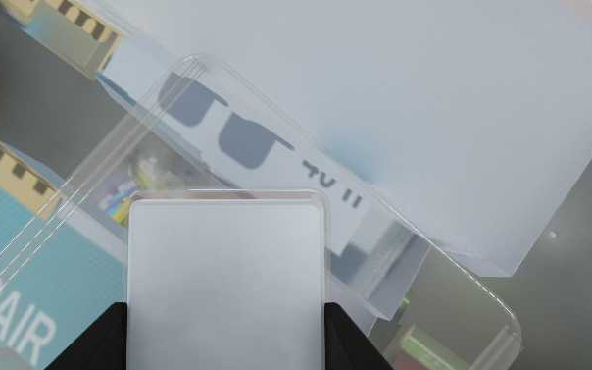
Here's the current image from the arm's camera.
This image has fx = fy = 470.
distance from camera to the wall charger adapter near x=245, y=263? 10.6 cm
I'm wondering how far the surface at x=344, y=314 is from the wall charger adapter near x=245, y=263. 2.5 cm
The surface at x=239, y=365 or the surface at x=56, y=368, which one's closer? the surface at x=56, y=368
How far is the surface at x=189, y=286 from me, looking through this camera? 10.4 cm
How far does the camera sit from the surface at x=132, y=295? 10.2 cm
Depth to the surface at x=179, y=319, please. 10.2 cm
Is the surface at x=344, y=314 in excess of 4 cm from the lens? yes
